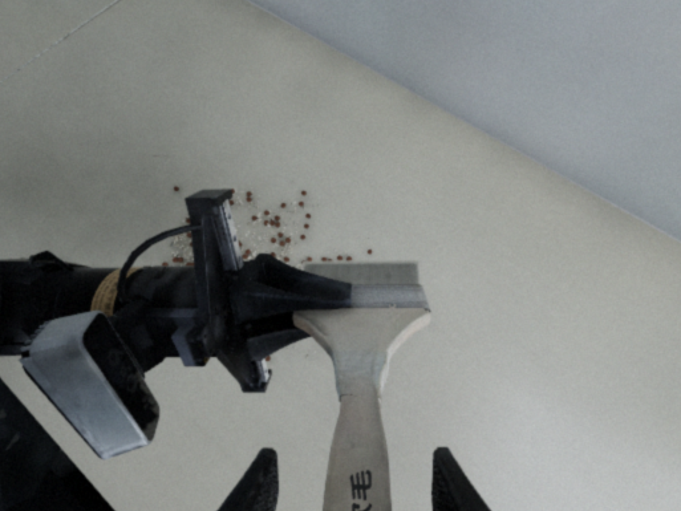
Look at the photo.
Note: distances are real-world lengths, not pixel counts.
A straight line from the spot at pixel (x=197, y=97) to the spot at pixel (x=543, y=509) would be 76.5 cm long.
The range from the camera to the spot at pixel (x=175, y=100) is 52.0 cm.
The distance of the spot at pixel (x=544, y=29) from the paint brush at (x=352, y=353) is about 40.0 cm.
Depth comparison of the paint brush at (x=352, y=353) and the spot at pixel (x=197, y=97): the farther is the spot at pixel (x=197, y=97).
